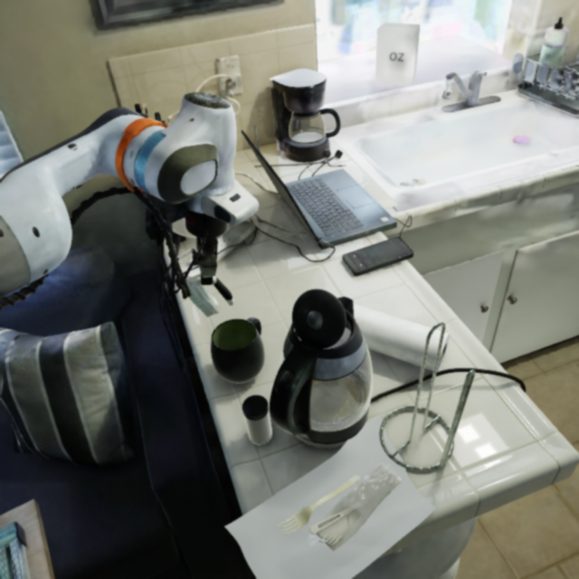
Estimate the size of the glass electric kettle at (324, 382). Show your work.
True size ≈ 25.4 cm
Edges: (310, 440), (347, 297)
Size in the image = sqrt((347 - 310)^2 + (440 - 297)^2) = 148 px
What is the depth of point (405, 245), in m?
1.315
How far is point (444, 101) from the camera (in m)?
1.978
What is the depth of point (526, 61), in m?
1.930
